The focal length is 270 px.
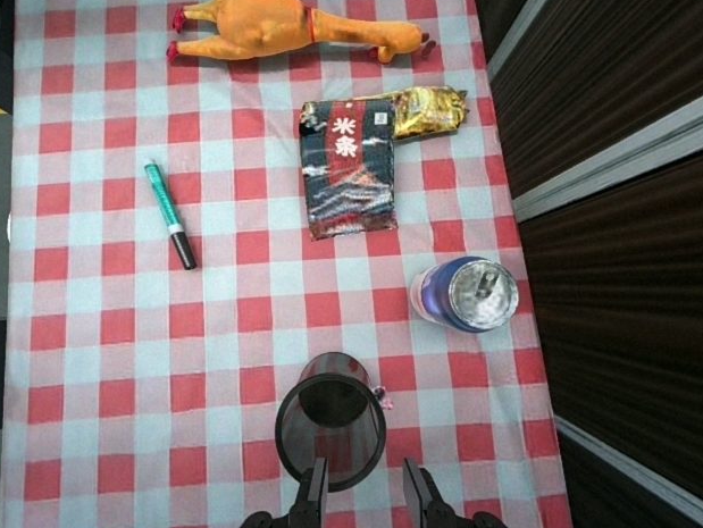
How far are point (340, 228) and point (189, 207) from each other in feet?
0.623

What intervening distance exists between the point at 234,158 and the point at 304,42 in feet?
0.538

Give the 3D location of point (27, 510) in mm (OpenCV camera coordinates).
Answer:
(-357, 272, 291)

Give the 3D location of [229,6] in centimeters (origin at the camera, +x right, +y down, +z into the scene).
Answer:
(-13.5, -28.6, 29.7)

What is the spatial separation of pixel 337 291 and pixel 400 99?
0.805 feet

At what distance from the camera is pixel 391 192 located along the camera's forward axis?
0.322m

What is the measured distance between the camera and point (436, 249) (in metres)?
0.331

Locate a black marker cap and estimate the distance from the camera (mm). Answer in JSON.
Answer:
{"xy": [178, 243], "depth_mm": 310}

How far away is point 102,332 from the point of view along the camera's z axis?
31.3cm

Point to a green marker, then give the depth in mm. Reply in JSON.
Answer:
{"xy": [166, 206], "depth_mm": 315}

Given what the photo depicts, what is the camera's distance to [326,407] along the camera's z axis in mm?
307

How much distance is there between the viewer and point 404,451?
0.305m

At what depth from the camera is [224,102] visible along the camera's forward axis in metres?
0.347

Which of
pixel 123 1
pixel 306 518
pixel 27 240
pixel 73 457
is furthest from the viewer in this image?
pixel 123 1

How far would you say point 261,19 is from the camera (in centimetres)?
30.1

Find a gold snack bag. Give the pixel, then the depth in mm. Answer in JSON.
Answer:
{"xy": [430, 105], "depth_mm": 325}

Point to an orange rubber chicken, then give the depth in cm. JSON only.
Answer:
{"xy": [244, 34], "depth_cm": 30.8}

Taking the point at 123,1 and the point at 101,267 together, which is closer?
the point at 101,267

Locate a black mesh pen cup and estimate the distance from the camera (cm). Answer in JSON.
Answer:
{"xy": [345, 421], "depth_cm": 30.6}

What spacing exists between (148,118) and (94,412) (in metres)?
0.361

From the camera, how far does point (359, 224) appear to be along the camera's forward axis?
327 millimetres

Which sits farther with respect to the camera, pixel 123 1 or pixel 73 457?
pixel 123 1
